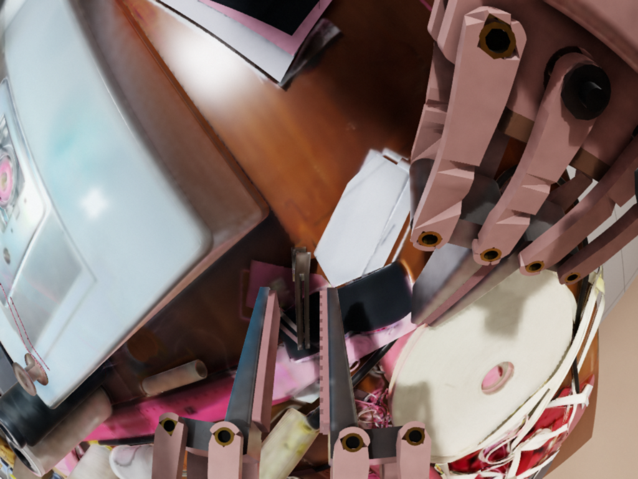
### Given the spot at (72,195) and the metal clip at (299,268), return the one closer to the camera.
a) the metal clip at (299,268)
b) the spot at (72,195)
b) the spot at (72,195)

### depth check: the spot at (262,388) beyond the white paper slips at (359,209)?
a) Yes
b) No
b) No

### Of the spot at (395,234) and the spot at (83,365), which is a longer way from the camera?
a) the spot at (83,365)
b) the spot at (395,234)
b) the spot at (395,234)

